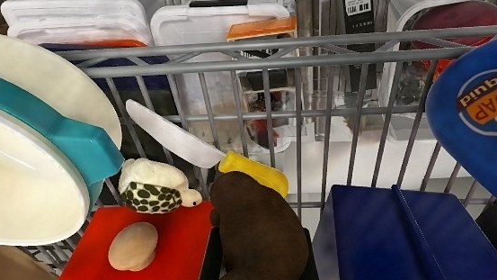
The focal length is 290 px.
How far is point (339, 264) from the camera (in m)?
0.178
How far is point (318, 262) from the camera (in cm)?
23.4
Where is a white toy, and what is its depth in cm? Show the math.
Location: (163, 189)
Edges: (119, 180), (202, 198)
Size in pixels = sqrt((202 - 119)^2 + (198 - 180)^2) = 85 px
Physical size: about 6.0 cm
Distance from the camera = focal length * physical size / size in pixels = 290 * 6.0 / 85 = 20.5 cm
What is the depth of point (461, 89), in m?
0.144
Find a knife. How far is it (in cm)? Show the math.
Location: (210, 154)
Edges: (130, 116), (287, 191)
Size in pixels = sqrt((287 - 130)^2 + (191 - 116)^2) = 174 px
Physical size: about 12.3 cm
Distance from the camera = focal length * physical size / size in pixels = 290 * 12.3 / 174 = 20.5 cm
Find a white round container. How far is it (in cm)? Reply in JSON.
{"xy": [43, 133], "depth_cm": 13.5}
